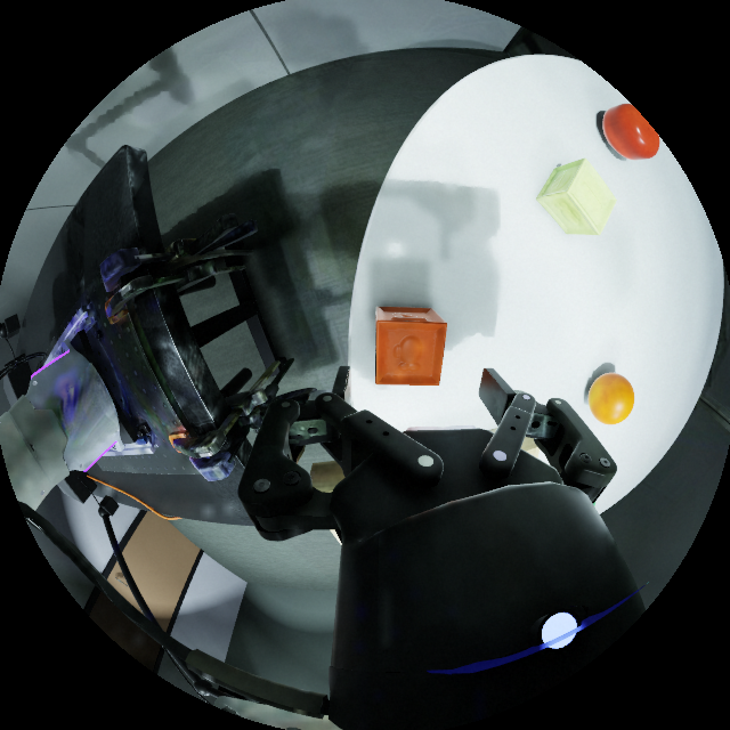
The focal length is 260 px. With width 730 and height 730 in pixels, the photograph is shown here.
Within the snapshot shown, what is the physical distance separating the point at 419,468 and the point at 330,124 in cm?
111.9

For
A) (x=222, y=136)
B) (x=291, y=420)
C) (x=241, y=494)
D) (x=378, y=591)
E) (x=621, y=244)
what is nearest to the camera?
(x=378, y=591)

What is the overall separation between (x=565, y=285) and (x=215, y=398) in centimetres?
42.7

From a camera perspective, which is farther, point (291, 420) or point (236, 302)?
point (236, 302)

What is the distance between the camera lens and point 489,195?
7.27 inches

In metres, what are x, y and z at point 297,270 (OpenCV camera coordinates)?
(-0.259, -0.359, 0.914)

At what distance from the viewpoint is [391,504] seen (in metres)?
0.07

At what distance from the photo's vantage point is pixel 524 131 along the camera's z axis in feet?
0.48

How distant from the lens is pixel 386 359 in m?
0.20

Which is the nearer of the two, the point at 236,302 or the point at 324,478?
the point at 324,478

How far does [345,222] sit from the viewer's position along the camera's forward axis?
2.749ft

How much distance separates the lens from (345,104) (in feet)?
2.04

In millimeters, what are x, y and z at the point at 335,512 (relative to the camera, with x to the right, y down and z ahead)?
(-9, 43, 67)

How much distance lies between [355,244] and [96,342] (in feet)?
2.77

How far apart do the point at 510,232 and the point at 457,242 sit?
5.8 centimetres

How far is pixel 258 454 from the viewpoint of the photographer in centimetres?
8.0

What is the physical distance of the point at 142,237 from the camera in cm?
18.0
